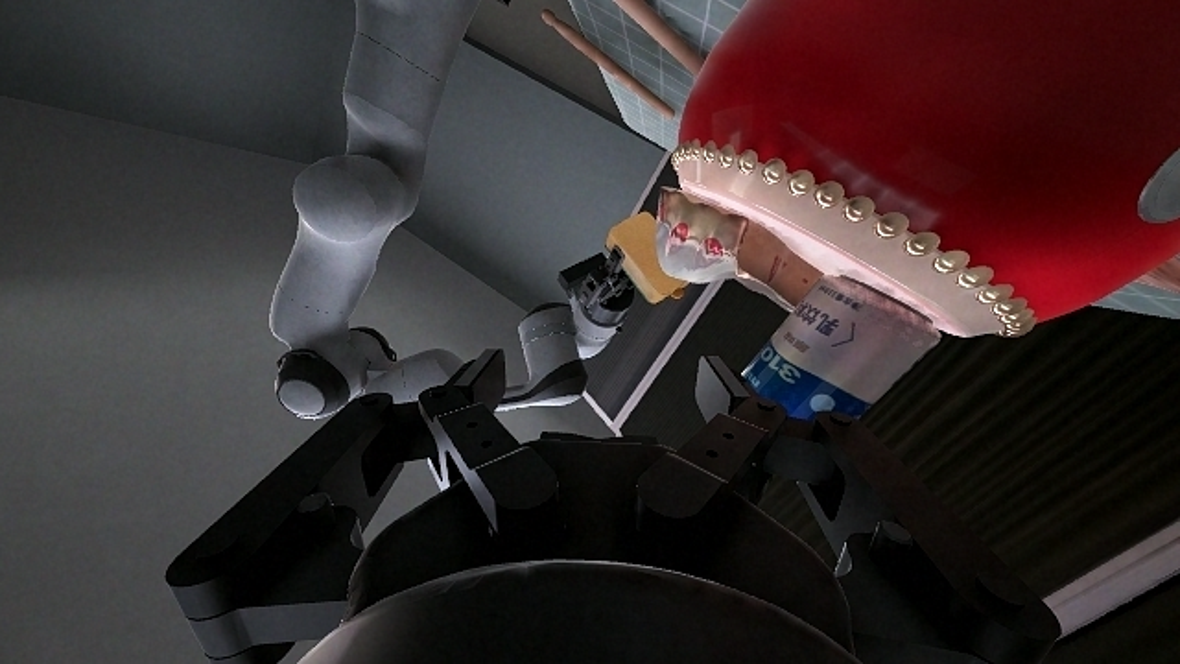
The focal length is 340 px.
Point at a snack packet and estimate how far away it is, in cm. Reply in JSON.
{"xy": [755, 257], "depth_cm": 20.3}
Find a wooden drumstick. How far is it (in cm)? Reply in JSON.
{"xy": [666, 37], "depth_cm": 33.2}
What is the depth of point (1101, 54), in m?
0.098
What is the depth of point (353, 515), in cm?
7.3
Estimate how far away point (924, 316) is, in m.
0.176
